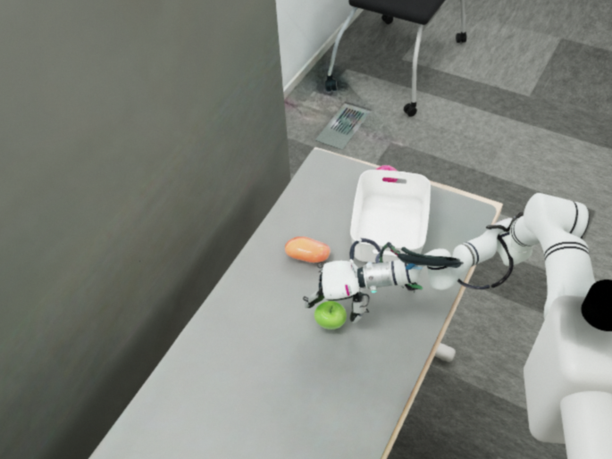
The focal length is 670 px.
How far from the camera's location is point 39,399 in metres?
1.60

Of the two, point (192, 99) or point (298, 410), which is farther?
point (192, 99)

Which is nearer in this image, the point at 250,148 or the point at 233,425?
the point at 233,425

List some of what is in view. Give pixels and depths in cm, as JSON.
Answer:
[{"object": "office chair", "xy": [398, 10], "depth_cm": 319.0}, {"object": "orange mango", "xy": [319, 254], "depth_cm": 181.2}, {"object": "green apple", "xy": [333, 318], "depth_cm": 165.5}]

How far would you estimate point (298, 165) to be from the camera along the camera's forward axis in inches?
126.68

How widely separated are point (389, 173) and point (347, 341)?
534 mm

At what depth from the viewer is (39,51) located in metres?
1.23

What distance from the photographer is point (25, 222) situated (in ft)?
4.44

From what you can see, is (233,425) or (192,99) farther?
(192,99)

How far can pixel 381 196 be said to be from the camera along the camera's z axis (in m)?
2.00

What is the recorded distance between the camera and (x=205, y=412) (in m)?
1.58

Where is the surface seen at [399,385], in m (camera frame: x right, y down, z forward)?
(0.226, 0.376, 1.610)

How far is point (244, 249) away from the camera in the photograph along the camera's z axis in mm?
1896

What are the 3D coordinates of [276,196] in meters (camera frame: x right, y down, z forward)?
(-0.110, -0.122, 2.490)

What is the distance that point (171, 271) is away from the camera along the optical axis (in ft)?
6.45

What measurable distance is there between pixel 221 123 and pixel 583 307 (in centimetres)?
116.0

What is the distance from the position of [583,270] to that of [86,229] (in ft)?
3.51

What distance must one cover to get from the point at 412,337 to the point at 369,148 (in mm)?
1717
